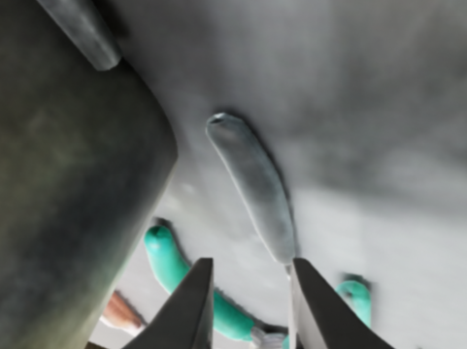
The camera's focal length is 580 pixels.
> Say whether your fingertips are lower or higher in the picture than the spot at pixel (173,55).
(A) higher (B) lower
(B)
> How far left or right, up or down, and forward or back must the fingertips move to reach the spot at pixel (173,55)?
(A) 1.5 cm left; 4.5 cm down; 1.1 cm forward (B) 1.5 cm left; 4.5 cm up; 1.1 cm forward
(B)
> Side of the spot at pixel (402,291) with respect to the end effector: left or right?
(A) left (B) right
(B)
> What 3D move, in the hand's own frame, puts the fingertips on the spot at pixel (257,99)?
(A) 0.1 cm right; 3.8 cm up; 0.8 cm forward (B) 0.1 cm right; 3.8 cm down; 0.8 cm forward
(A)
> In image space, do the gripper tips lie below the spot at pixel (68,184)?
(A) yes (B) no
(A)
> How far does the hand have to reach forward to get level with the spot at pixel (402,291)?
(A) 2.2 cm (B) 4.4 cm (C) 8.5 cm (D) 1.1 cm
(A)
